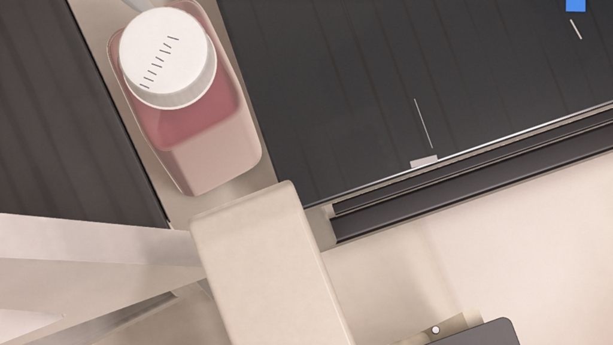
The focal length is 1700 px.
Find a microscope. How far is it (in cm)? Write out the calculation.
Pixel: (247, 266)
Edges: (216, 303), (323, 261)
Span in pixels = sqrt((323 - 216)^2 + (303 - 261)^2) = 115 px
Physical span: about 3.5 cm
Distance = focal length * physical span / span in pixels = 1700 * 3.5 / 115 = 51.7 cm
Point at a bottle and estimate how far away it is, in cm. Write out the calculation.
Pixel: (169, 81)
Edges: (135, 120), (235, 73)
Span in pixels = sqrt((235 - 135)^2 + (120 - 73)^2) = 110 px
Physical span: about 5.0 cm
Distance = focal length * physical span / span in pixels = 1700 * 5.0 / 110 = 77.3 cm
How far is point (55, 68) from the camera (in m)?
0.76
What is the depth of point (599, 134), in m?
0.88
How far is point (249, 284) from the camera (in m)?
0.52
